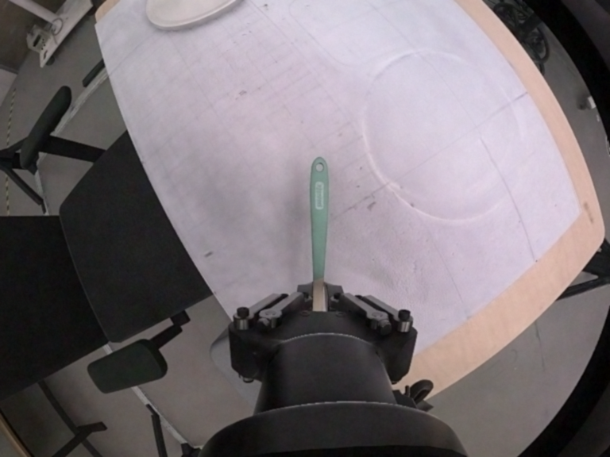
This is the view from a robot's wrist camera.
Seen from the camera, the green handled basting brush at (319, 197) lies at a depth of 220 mm.
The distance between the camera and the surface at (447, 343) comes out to 294 mm.
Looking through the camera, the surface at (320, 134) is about 272 mm away.
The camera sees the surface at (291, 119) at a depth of 274 mm.
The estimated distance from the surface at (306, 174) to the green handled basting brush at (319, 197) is 66 mm.
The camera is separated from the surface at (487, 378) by 879 mm.
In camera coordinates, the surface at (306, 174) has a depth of 277 mm.
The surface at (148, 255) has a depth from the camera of 528 mm.
